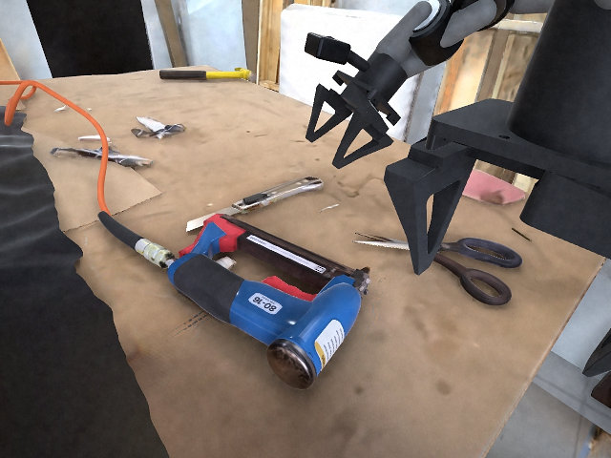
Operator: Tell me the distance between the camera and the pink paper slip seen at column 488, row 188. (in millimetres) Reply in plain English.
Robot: I'd say 545 millimetres.
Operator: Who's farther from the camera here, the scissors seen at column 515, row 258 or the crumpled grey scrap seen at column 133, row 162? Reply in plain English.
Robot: It's the crumpled grey scrap.
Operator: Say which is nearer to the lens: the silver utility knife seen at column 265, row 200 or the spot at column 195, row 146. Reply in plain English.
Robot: Closer: the silver utility knife seen at column 265, row 200
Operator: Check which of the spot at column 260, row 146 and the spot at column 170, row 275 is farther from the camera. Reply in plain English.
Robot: That would be the spot at column 260, row 146.
